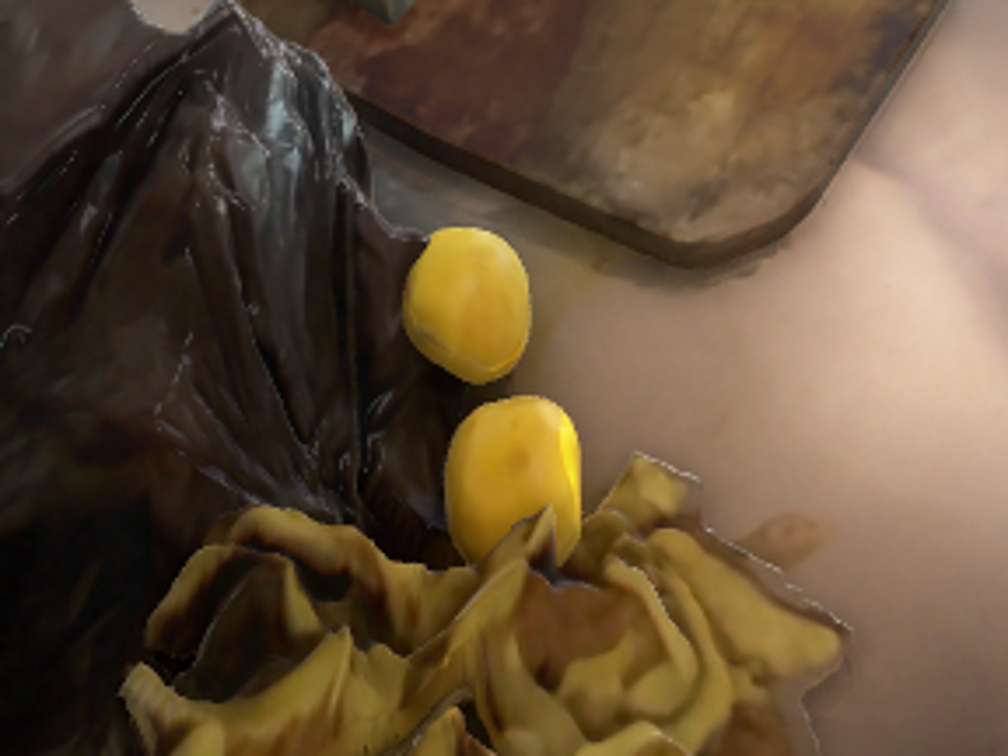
Side to side, the width of the peeled yellow potato at (470, 292) is about 5 centimetres.
Along the camera's viewing axis, the peeled yellow potato at (470, 292) is 47 centimetres out.
